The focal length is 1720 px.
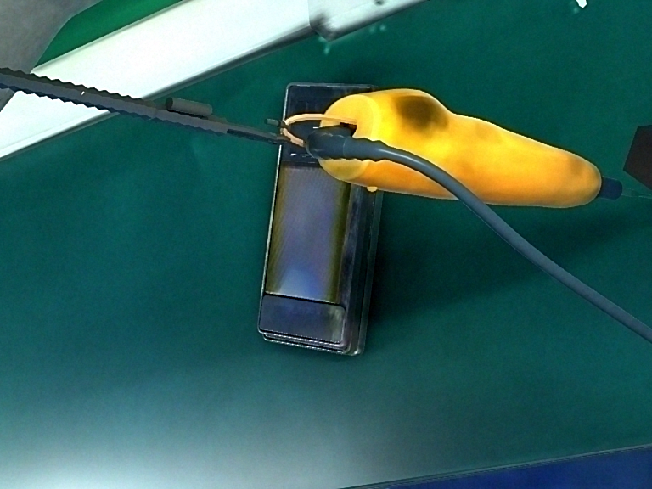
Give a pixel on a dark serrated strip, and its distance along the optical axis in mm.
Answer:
[81,97], 621 mm

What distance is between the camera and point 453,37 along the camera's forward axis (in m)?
1.066

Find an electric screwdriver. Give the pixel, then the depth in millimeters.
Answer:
(469,151), 747 millimeters

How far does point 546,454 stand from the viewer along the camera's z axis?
3.249 feet

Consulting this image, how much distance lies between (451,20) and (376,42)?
2.48 inches

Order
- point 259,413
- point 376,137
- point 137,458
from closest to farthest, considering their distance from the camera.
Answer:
1. point 376,137
2. point 259,413
3. point 137,458

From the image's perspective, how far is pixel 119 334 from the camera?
126.7 cm

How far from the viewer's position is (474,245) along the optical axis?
1.040 m

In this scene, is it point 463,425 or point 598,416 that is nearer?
point 598,416

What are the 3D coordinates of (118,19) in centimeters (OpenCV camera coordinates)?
(-15.8, -17.1, 130.3)

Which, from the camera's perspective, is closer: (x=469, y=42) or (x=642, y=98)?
(x=642, y=98)

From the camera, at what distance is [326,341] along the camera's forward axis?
1089 mm

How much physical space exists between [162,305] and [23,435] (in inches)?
7.42

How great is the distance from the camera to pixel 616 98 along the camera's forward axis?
977mm

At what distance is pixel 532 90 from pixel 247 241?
0.255 meters

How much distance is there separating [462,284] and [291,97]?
182 mm

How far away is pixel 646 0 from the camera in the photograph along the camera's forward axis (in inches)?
38.15

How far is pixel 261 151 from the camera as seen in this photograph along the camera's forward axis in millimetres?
1178

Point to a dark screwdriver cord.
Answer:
(327, 137)

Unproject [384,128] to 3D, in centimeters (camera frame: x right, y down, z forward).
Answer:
(2.4, -4.8, 70.8)
